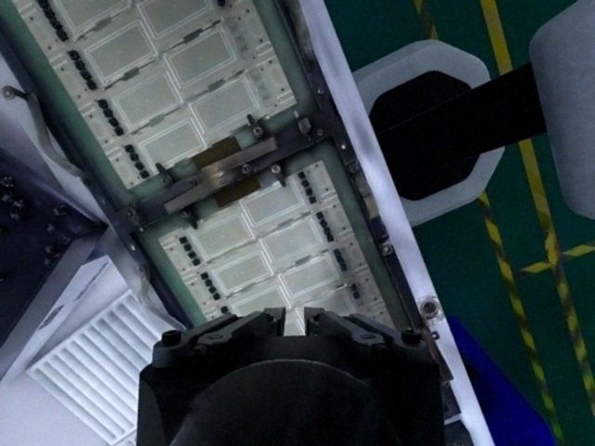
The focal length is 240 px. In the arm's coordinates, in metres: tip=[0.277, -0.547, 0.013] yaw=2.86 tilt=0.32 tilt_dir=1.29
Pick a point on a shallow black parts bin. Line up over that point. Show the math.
Shallow black parts bin: at (30, 307)
Going straight down, the gripper lands at: (295, 275)
Error right in the image ≈ -0.240 m
Error up in the image ≈ -0.012 m
Image right, in the arm's axes = (cos(yaw), sin(yaw)) = (cos(2.86), sin(2.86)) = (-0.961, 0.278)
Image up, in the arm's axes = (-sin(yaw), cos(yaw)) = (-0.278, -0.961)
Move = error right × image right + error up × image up = -0.240 × (-0.961, 0.278) + (-0.012) × (-0.278, -0.961) = (0.234, -0.055) m
Goal = tip + move = (0.277, -0.547) + (0.234, -0.055) = (0.511, -0.602) m
Distance to move = √(0.234² + (-0.055)²) = 0.240 m
Lined up to begin with (within 0.02 m)? 0.240 ≥ 0.02, so no
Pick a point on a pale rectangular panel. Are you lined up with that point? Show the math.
Pale rectangular panel: at (258, 91)
Going straight down, the gripper lands at: (295, 275)
Error right in the image ≈ -0.034 m
Error up in the image ≈ 0.181 m
Image right, in the arm's axes = (cos(yaw), sin(yaw)) = (cos(2.86), sin(2.86)) = (-0.961, 0.278)
Image up, in the arm's axes = (-sin(yaw), cos(yaw)) = (-0.278, -0.961)
Move = error right × image right + error up × image up = -0.034 × (-0.961, 0.278) + 0.181 × (-0.278, -0.961) = (-0.018, -0.183) m
Goal = tip + move = (0.277, -0.547) + (-0.018, -0.183) = (0.259, -0.730) m
Distance to move = √((-0.018)² + (-0.183)²) = 0.184 m
Lined up (within 0.02 m)? 0.184 ≥ 0.02, so no
